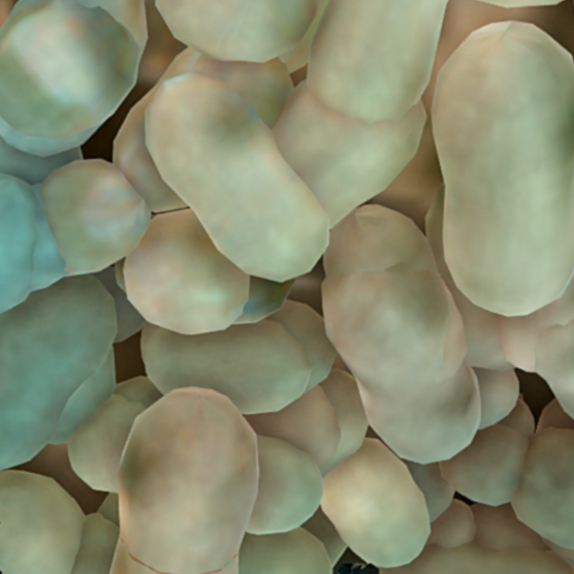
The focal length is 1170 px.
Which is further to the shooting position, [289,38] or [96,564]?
[96,564]

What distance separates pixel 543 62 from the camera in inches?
3.99

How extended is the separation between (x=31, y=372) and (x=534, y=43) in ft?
0.213

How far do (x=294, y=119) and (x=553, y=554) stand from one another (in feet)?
0.277

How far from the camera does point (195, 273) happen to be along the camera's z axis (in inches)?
4.78

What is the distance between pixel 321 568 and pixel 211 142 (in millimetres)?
65

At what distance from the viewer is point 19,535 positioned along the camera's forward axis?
13.7 cm

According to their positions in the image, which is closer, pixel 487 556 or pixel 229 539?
pixel 229 539

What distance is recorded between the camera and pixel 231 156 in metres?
0.110

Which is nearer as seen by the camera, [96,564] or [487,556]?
[96,564]

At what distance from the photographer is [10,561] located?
136 millimetres

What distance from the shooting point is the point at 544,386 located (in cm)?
15.8

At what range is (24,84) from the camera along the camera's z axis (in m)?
0.109

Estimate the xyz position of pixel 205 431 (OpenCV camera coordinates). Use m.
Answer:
(-0.008, 0.014, 0.116)

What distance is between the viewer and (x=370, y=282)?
0.121 metres

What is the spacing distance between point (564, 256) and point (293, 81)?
33mm

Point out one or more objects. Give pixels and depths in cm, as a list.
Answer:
- beige peanut pod (202, 507): 11.6 cm

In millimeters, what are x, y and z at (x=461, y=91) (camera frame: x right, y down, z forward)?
(15, -17, 103)
